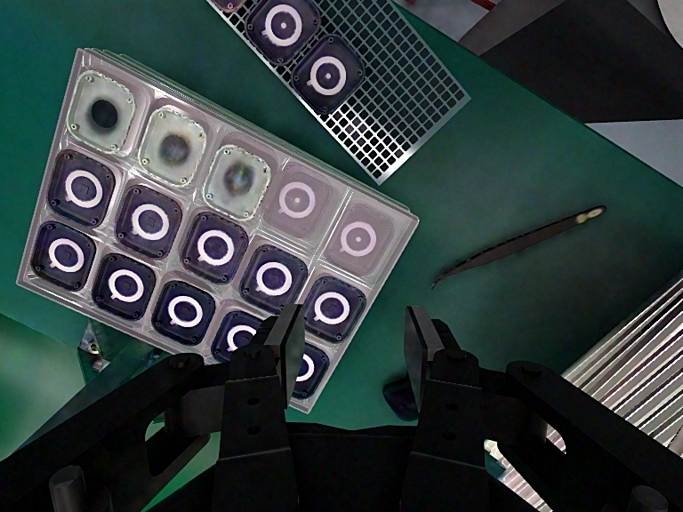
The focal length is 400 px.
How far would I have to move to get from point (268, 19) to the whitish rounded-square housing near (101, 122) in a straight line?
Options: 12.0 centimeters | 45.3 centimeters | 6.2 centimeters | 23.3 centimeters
12.0 centimeters
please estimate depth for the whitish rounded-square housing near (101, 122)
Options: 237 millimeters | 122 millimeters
237 millimeters
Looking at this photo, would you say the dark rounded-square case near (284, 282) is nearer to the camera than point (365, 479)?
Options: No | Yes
No
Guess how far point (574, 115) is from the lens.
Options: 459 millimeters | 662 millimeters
459 millimeters
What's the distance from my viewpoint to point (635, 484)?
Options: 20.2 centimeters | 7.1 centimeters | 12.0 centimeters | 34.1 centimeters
7.1 centimeters
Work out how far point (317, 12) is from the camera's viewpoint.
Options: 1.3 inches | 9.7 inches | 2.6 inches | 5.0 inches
9.7 inches
